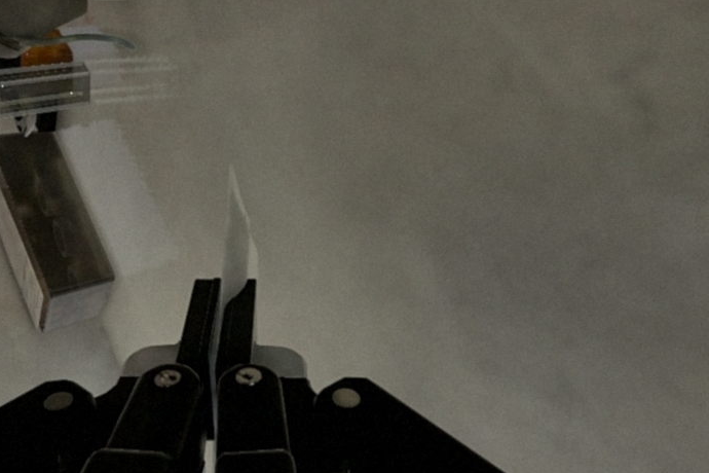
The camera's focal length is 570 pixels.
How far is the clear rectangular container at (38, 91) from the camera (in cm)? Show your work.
Physical span ≈ 3.9 cm
Edges: (36, 65), (42, 111)
Span in the image = √((42 − 36)² + (111 − 65)²) = 46 px
Depth = focal length × physical span ÷ span in the image = 570 × 3.9 ÷ 46 = 48.3 cm
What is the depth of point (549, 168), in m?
0.189
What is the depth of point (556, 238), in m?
0.193
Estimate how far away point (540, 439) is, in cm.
21.9
